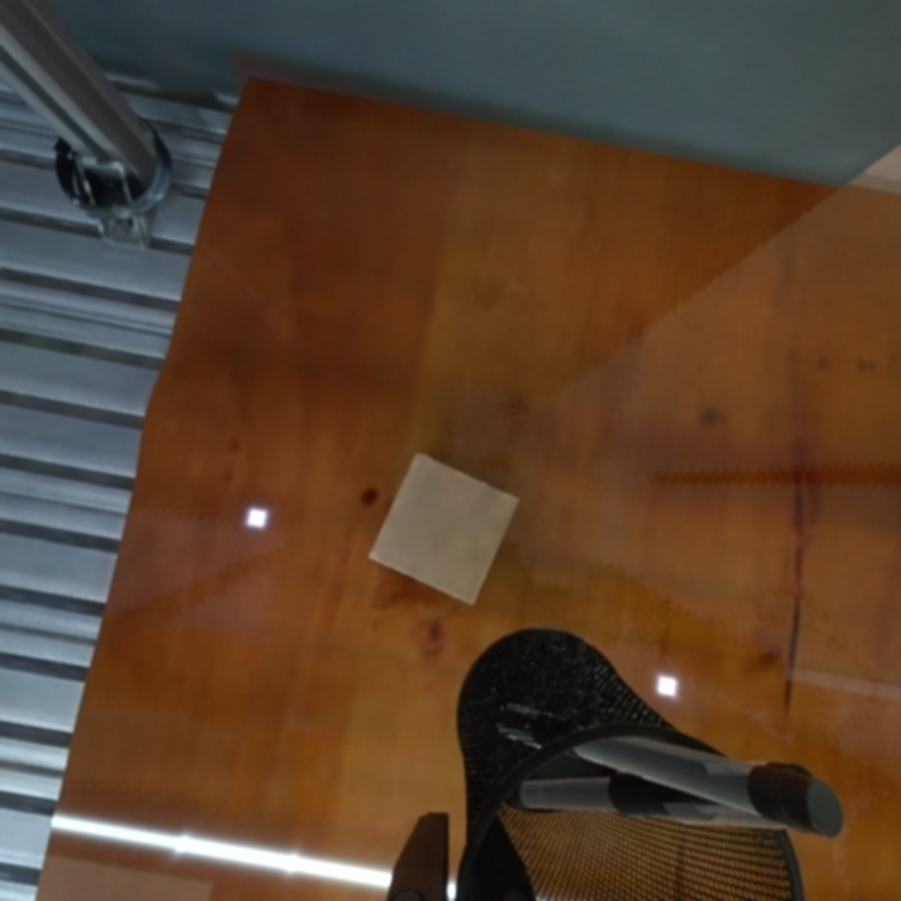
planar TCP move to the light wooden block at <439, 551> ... Left: 0.8 cm / up: 7.7 cm.
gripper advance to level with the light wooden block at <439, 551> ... 8.0 cm.
